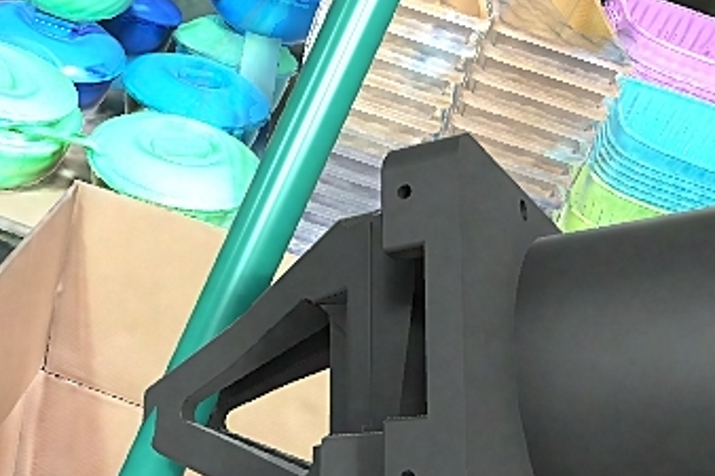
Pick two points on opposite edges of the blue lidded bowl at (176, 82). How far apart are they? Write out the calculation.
Physical span: about 18.5 cm
Edge pixels: (125, 68), (268, 109)
Apparent span = sqrt((268 - 125)^2 + (109 - 68)^2) = 149 px
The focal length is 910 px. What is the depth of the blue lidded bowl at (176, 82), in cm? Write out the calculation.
Depth = focal length * physical span / apparent span = 910 * 18.5 / 149 = 113.0 cm
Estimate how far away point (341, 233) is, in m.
0.18
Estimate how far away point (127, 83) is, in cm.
110.3
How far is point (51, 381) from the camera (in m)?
0.95
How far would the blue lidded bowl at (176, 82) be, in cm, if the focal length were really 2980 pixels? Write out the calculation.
Depth = focal length * physical span / apparent span = 2980 * 18.5 / 149 = 370.0 cm
